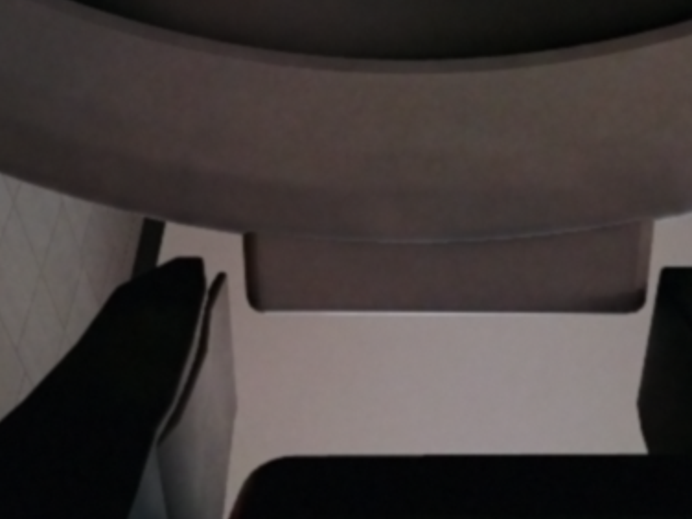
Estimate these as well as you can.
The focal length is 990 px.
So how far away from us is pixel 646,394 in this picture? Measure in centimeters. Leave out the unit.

11.9

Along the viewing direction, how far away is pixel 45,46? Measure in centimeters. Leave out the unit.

10.1

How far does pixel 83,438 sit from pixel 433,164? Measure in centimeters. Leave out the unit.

4.5

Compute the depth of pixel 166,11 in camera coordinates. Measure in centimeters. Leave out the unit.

10.3

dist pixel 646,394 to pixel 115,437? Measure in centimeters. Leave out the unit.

6.5

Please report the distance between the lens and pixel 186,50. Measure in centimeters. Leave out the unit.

10.1

